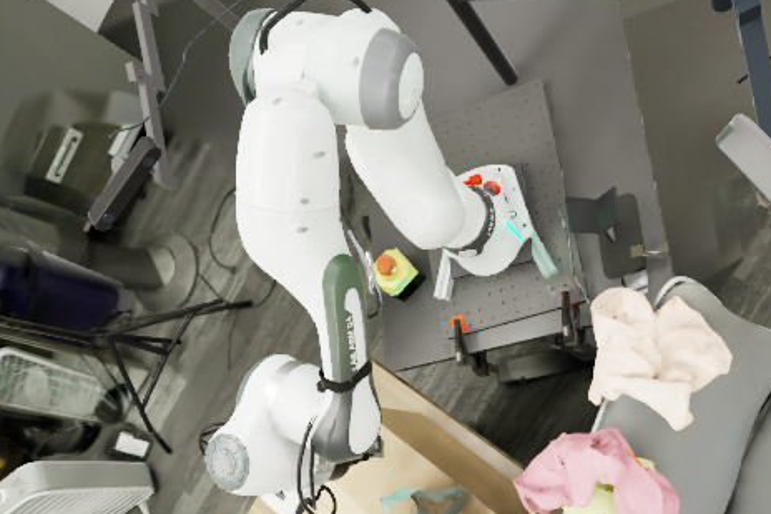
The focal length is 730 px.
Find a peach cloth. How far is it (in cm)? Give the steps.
Position in the image: (632, 365)
Edges: (594, 338), (715, 375)
Apparent span = sqrt((715 - 594)**2 + (375 - 338)**2) = 127 px
Actual span ~ 16.6 cm
Depth = focal length * actual span / apparent span = 730 * 16.6 / 127 = 95.4 cm
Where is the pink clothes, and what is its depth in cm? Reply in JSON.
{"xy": [635, 493], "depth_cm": 96.6}
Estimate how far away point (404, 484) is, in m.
1.234
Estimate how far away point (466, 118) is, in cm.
151.3
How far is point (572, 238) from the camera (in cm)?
138.3
